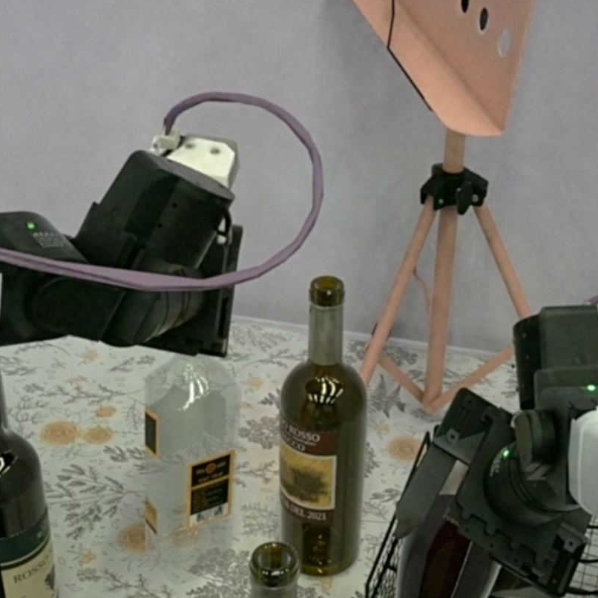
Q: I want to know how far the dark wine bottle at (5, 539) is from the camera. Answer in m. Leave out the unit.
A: 0.90
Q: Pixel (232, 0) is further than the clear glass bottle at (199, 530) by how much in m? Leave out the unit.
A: 0.22
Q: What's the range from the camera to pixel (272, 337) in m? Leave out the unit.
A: 1.39
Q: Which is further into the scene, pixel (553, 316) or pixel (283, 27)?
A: pixel (283, 27)
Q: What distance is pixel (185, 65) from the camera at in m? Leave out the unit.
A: 1.29
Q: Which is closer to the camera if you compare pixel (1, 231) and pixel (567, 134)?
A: pixel (1, 231)
